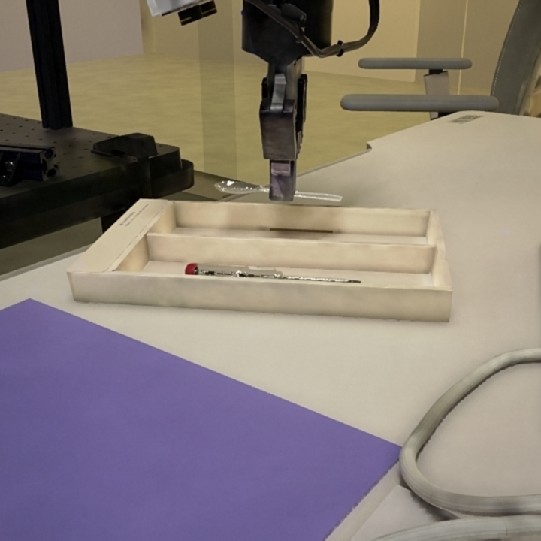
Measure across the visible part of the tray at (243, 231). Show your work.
Real span: about 28.9 cm
Edges: (90, 246), (448, 266)
Span in pixels = sqrt((448 - 90)^2 + (266 - 246)^2) = 359 px
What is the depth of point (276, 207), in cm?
70.0
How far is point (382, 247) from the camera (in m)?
0.602
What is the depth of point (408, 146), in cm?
102.6
